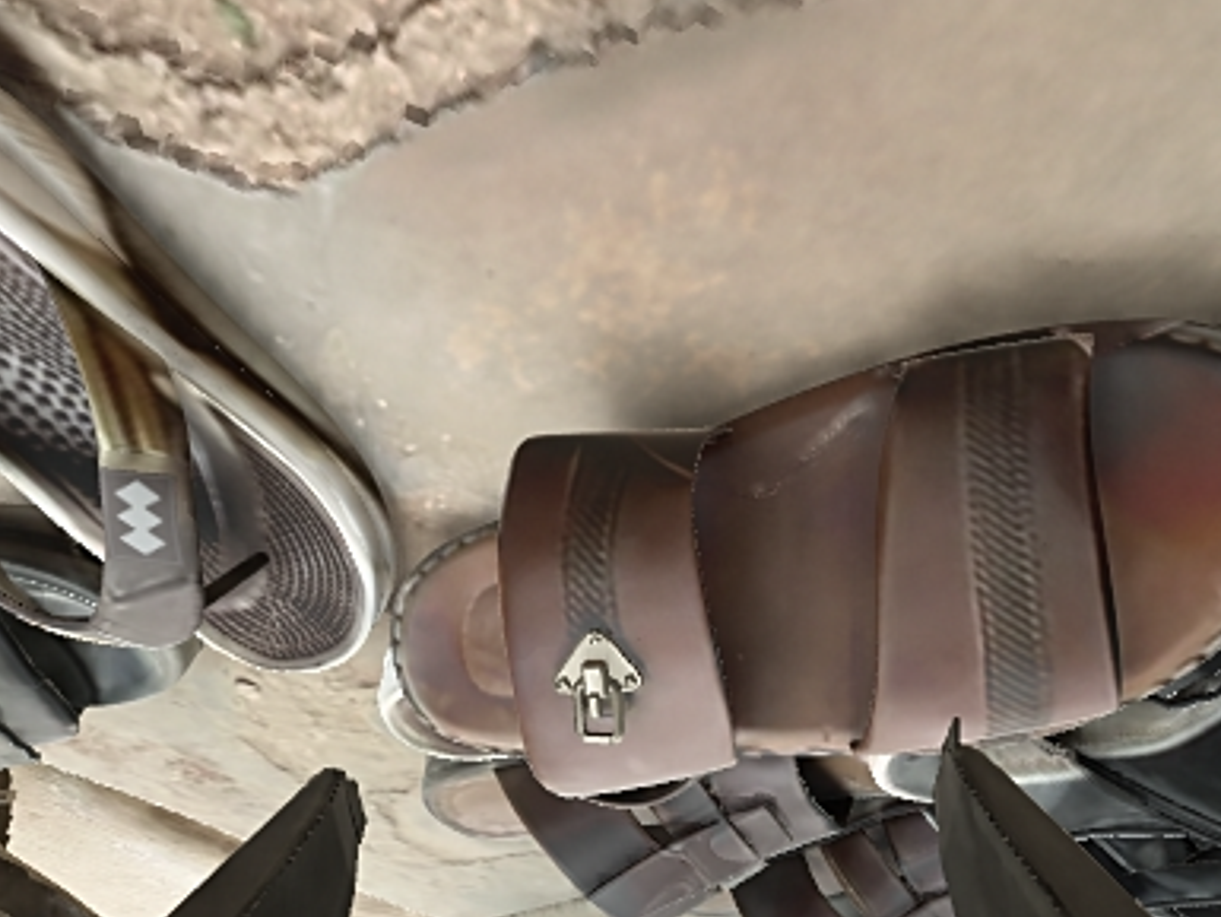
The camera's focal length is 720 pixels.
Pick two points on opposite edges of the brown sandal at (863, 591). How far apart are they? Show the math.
Actual span ≈ 10.9 cm
Opposite edges: (818, 384), (899, 755)
Apparent span = √((899 − 818)² + (755 − 384)²) = 380 px
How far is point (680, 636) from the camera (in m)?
0.18
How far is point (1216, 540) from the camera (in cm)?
19.1
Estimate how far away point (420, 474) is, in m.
0.28
